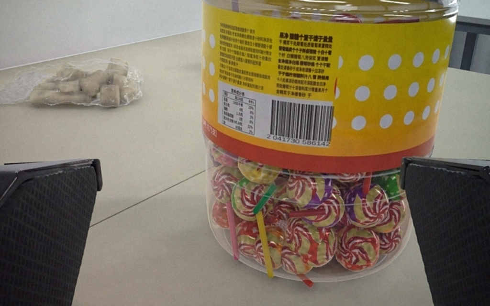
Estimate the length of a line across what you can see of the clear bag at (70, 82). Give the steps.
Actual size ≈ 16.1 cm
Edge pixels: (7, 82), (143, 82)
Size in the image = 143 - 7 = 136 px
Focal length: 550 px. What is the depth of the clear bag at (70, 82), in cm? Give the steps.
Depth = focal length * actual size / size in the image = 550 * 16.1 / 136 = 65.1 cm
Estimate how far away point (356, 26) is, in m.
0.258
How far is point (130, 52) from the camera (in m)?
0.853
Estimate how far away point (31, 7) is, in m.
0.770
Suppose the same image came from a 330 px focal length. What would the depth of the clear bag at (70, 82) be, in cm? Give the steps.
Depth = focal length * actual size / size in the image = 330 * 16.1 / 136 = 39.1 cm
